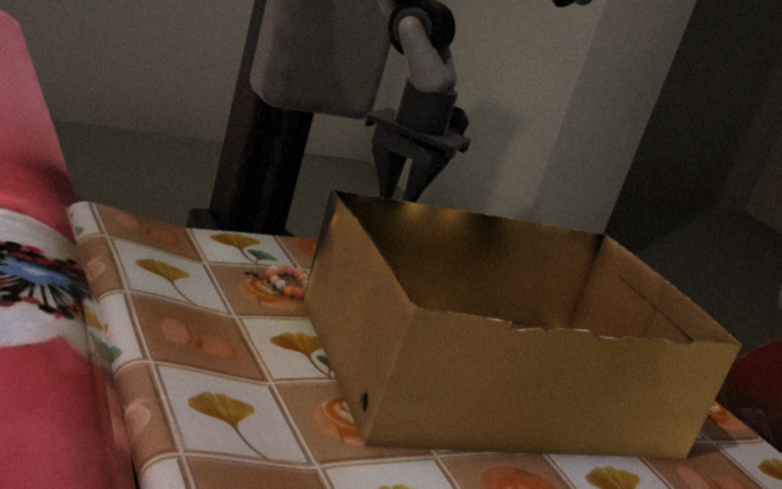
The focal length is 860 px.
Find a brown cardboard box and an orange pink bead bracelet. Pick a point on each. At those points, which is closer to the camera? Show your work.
Brown cardboard box: at (534, 333), depth ≈ 63.6 cm
Orange pink bead bracelet: at (274, 272), depth ≈ 84.3 cm
Depths: 63.6 < 84.3
Closer: brown cardboard box
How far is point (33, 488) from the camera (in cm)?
46.1
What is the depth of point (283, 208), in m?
1.361
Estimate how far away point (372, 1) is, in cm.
114.3
